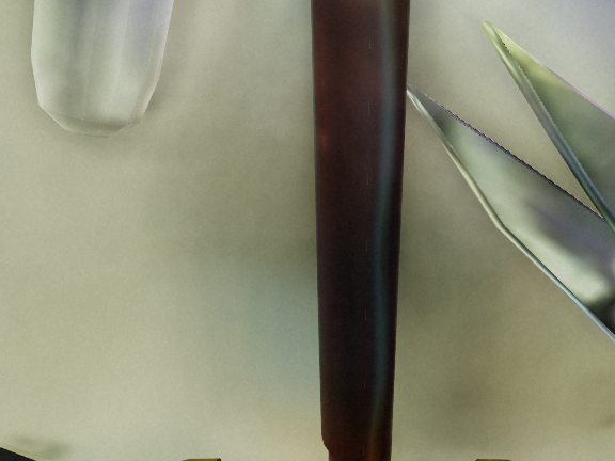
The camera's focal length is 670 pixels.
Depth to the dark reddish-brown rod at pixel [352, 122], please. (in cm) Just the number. 7.9
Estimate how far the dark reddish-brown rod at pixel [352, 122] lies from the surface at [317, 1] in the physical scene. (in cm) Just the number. 1.4
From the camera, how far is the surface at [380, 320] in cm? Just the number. 9.1
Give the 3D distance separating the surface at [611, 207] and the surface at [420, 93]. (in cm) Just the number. 2.8
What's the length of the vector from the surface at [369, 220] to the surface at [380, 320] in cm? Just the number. 1.5
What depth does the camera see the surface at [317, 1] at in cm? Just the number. 7.7
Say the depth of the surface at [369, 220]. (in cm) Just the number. 8.4
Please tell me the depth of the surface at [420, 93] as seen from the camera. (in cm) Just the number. 8.1
